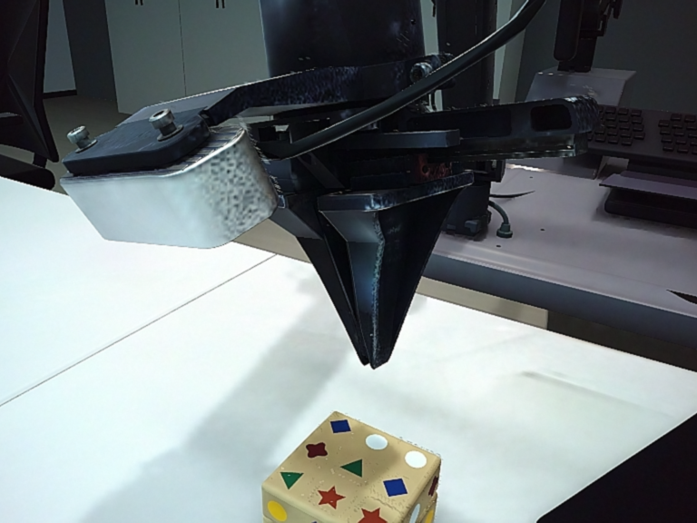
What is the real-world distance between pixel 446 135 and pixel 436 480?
0.157 m

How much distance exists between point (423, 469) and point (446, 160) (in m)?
0.136

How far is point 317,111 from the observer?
18.9 cm

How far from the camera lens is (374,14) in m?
0.182

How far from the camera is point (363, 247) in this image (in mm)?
204

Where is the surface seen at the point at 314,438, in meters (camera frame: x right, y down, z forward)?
(-0.016, 0.081, 0.259)

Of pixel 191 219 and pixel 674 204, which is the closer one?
pixel 191 219

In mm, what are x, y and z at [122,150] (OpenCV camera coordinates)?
(-57, -28, 142)

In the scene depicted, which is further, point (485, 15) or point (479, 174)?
point (479, 174)

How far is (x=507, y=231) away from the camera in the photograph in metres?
0.664

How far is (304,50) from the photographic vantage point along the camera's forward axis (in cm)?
18.5

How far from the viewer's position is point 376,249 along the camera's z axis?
200 mm

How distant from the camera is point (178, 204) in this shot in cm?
13.2

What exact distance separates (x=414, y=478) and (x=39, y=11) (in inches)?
73.86

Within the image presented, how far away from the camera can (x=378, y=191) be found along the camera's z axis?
0.629ft

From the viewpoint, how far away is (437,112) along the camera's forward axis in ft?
0.600

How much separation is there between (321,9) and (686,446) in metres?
0.329

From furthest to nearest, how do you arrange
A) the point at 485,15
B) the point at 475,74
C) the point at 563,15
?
the point at 563,15
the point at 475,74
the point at 485,15

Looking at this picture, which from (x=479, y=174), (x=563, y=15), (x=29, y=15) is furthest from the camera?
(x=29, y=15)

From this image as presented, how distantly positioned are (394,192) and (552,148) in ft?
0.159

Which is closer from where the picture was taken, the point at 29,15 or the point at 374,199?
the point at 374,199

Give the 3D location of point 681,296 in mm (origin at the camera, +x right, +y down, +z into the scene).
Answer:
(315, 33, 543)

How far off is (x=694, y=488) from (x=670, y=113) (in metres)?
0.767
